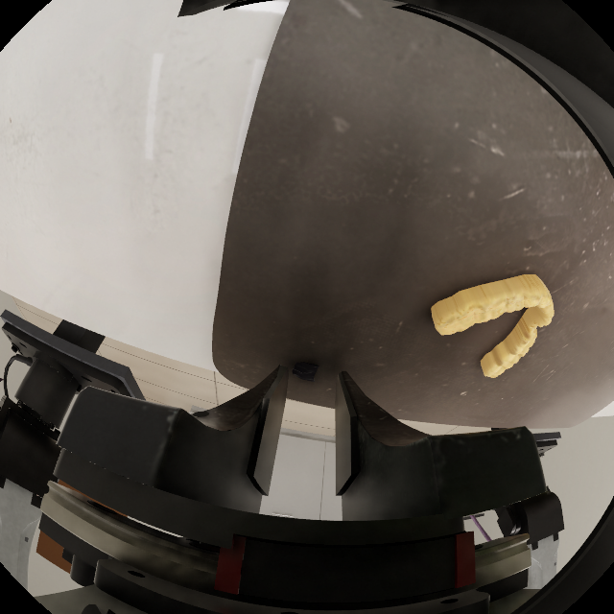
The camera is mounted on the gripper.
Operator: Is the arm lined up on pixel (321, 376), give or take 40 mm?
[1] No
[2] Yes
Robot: 2
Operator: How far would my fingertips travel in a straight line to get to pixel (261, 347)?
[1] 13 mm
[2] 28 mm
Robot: 2
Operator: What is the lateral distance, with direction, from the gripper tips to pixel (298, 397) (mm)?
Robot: Left: 9 mm.
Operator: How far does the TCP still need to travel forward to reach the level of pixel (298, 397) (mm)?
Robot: 7 mm.
